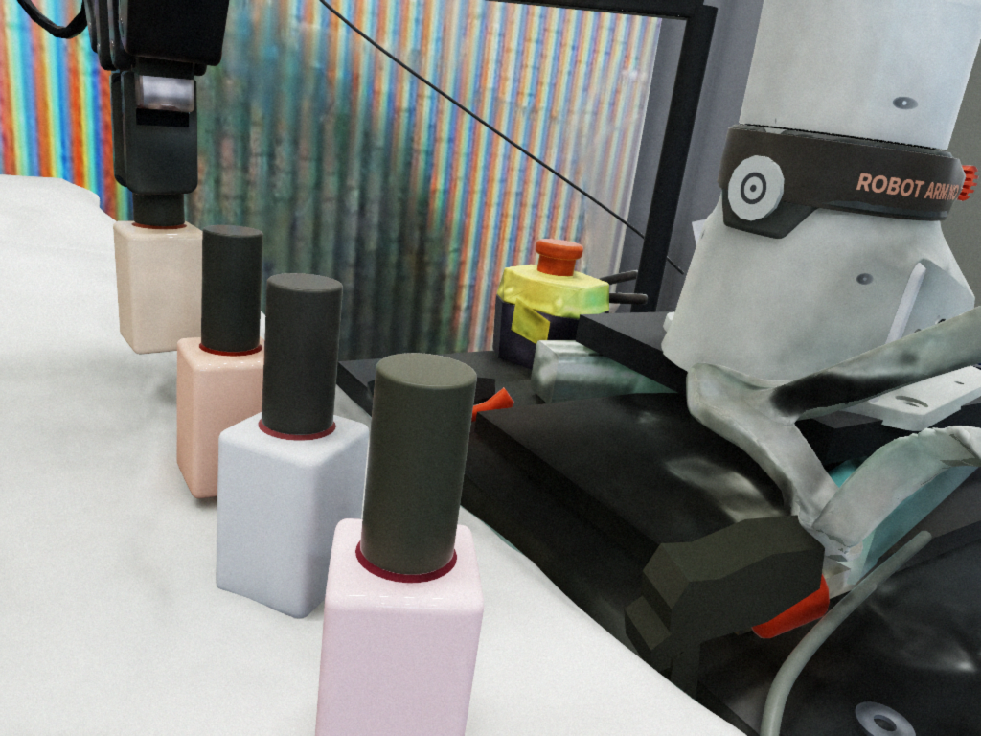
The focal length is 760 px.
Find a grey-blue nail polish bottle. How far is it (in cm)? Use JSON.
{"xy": [267, 556], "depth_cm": 17.9}
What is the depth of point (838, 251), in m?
0.393
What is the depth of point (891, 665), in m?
0.320
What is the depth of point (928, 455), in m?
0.268
